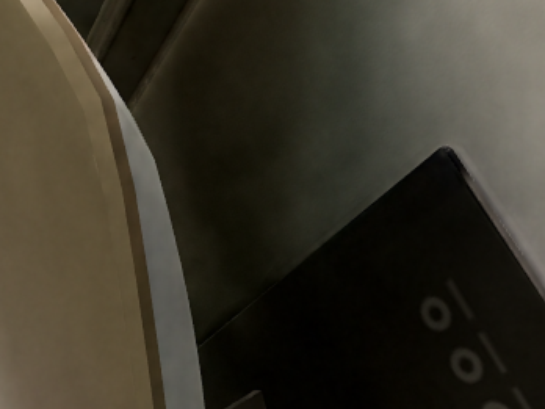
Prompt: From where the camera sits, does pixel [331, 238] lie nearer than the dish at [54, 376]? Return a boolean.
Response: False

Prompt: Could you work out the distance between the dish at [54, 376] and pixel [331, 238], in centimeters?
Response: I get 21.3 cm.

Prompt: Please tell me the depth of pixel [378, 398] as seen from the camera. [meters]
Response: Around 0.340 m.

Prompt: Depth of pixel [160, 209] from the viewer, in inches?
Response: Around 2.7 in.

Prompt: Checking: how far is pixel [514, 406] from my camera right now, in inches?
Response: Roughly 11.3 in from the viewpoint.

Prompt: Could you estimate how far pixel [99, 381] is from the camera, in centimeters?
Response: 12.8 cm or so.

